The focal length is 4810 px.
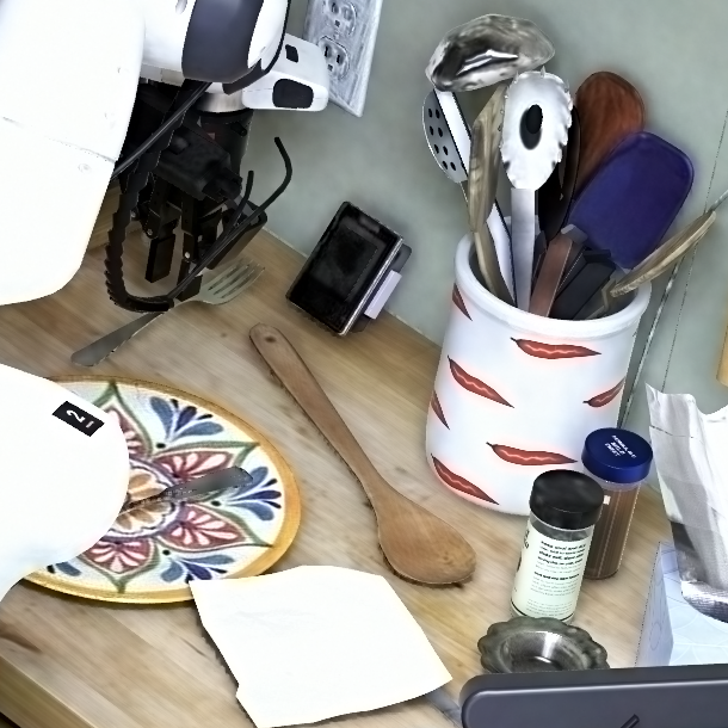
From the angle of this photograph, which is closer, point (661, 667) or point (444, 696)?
point (661, 667)

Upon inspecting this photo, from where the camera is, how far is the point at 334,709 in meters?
3.28

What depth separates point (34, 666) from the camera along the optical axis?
129.38 inches

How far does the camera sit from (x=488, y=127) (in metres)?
3.40

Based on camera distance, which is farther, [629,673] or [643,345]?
[643,345]

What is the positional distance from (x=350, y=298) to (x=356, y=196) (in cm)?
9.2

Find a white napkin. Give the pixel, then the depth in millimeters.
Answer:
[267, 639], 3323 millimeters

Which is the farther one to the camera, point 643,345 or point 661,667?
point 643,345

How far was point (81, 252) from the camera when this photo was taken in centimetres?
292.7

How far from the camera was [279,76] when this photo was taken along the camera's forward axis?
3504 millimetres

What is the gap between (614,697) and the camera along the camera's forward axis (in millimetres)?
2488

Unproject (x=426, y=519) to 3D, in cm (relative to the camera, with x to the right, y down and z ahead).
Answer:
(4.5, 11.3, 348.2)

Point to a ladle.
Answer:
(486, 36)

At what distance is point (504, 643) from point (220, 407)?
0.32 meters

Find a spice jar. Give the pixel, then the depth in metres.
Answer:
[556, 553], 3.366 metres

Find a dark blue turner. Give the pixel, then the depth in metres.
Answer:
(635, 216), 3.467 metres

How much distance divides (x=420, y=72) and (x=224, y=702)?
22.36 inches

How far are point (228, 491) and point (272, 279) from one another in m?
0.30

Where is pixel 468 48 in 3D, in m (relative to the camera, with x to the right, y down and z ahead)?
(0.075, -0.226, 3.445)

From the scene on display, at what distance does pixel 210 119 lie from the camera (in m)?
3.51

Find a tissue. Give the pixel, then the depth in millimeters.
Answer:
(721, 503), 3200 millimeters

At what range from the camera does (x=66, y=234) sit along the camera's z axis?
114.33 inches
